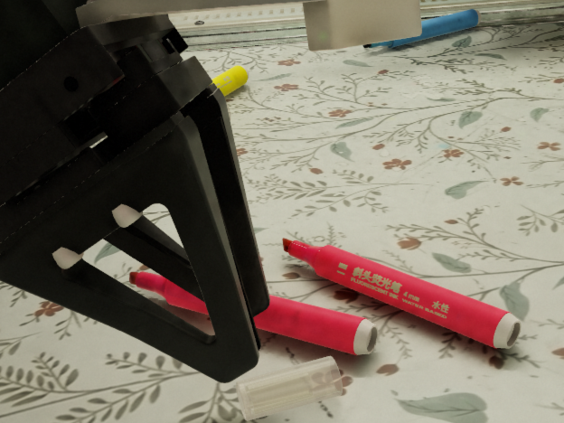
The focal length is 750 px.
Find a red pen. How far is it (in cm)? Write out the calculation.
Pixel: (320, 332)
Endpoints: (311, 342), (320, 307)
Apparent size = √((320 - 311)² + (342 - 307)²) = 36 px
Actual size ≈ 1.5 cm
Depth = focal length × actual size / apparent size = 750 × 1.5 / 36 = 31.2 cm
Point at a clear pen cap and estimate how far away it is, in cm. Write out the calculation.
Pixel: (296, 390)
Endpoints: (238, 402), (339, 374)
Apparent size = √((339 - 238)² + (402 - 374)²) = 105 px
Actual size ≈ 3.8 cm
Depth = focal length × actual size / apparent size = 750 × 3.8 / 105 = 27.1 cm
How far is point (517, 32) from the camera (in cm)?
65.0
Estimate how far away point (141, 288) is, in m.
0.352
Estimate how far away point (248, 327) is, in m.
0.224
